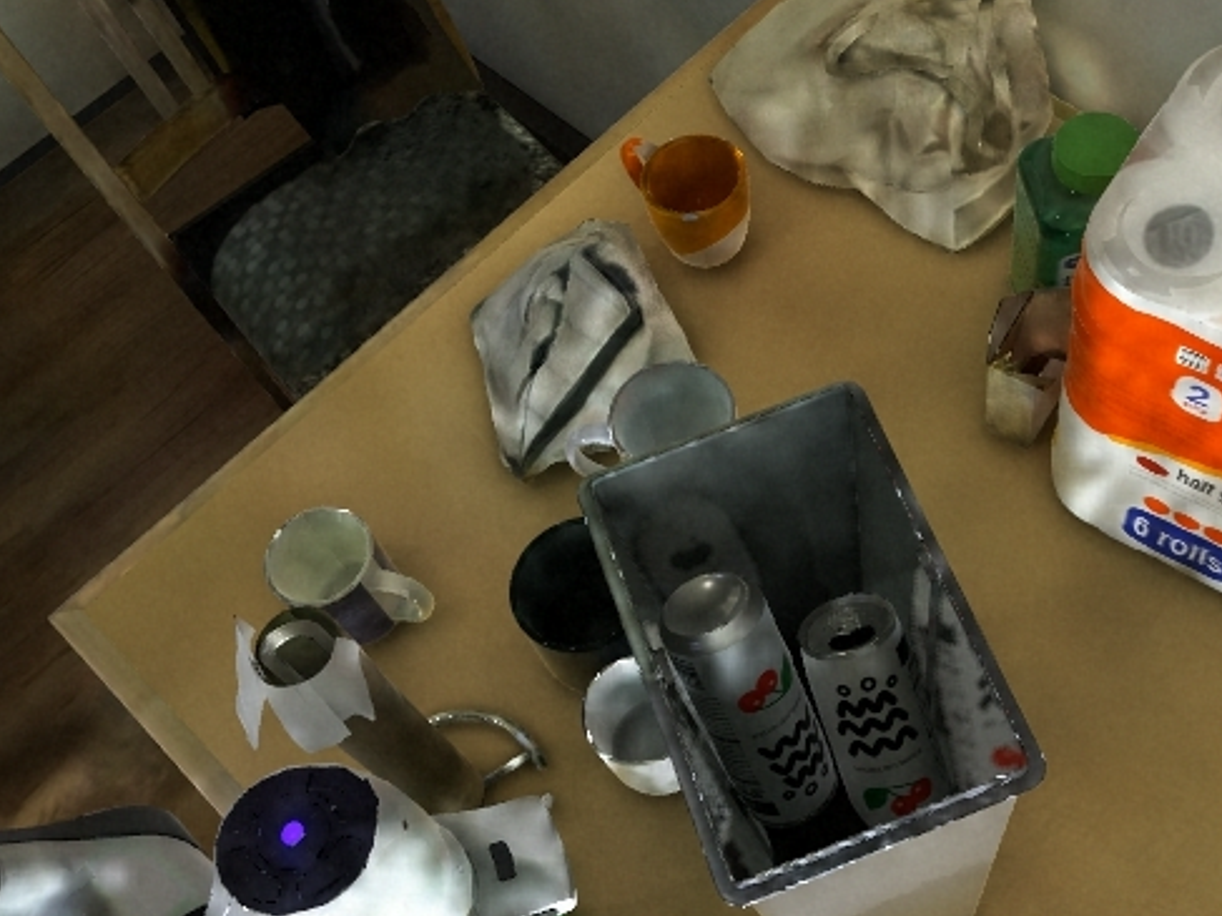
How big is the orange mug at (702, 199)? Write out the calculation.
Actual size ≈ 10.6 cm
Endpoints: (672, 139), (731, 258)
Size in pixels = √((731 - 672)² + (258 - 139)²) = 133 px
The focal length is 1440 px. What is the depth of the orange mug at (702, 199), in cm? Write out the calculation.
Depth = focal length · actual size / size in pixels = 1440 · 10.6 / 133 = 114.8 cm
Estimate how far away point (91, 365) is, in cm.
220.2
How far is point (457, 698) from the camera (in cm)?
104.7
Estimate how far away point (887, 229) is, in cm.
120.7
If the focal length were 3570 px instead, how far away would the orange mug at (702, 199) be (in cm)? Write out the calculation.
Depth = focal length · actual size / size in pixels = 3570 · 10.6 / 133 = 284.5 cm
